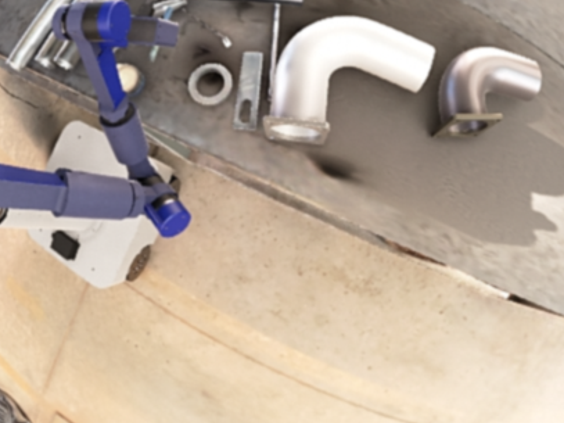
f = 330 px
Of the curved steel pipe fitting near (462, 75) and the point at (32, 280), the lower depth value goes to the curved steel pipe fitting near (462, 75).
Measured in 3D, the distance from the flat steel plate near (250, 67) to the curved steel pipe fitting near (462, 75) is 1.4 feet.
The Euclidean distance from the point at (269, 214) to the point at (354, 273) measures 1.6 feet.
From the viewpoint of this photo, the flat steel plate near (250, 67) is 2.0 feet away.
